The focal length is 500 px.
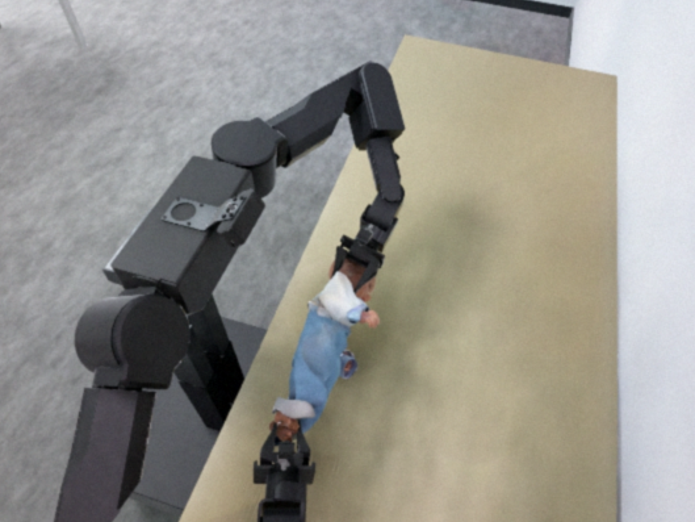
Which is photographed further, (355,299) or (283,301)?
(283,301)

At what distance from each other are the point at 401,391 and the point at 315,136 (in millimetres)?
585

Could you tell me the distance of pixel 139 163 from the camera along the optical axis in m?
2.629

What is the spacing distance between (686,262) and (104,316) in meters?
1.051

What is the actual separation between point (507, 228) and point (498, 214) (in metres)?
0.053

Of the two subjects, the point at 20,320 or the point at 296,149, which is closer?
the point at 296,149

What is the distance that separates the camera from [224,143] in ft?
3.015

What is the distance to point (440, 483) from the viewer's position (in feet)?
3.269

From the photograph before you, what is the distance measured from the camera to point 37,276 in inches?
86.29

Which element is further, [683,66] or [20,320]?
[20,320]

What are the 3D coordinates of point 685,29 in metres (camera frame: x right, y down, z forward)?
(0.905, -0.620, 1.309)

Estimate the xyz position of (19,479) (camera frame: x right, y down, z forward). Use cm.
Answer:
(-109.7, 72.9, 169.8)

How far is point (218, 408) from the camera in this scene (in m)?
1.392

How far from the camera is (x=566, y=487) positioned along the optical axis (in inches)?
39.11

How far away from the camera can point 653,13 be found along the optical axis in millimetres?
1626

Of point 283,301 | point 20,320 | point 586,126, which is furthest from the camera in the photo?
point 20,320

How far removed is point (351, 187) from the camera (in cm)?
149.6

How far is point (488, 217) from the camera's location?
1430mm

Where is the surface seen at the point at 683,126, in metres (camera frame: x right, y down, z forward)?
(0.795, -0.317, 1.155)

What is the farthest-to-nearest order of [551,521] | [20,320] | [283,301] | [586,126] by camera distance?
[20,320]
[586,126]
[283,301]
[551,521]

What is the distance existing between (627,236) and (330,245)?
0.808m

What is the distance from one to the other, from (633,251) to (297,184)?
167.1 centimetres

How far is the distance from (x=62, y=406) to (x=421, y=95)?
1724 mm
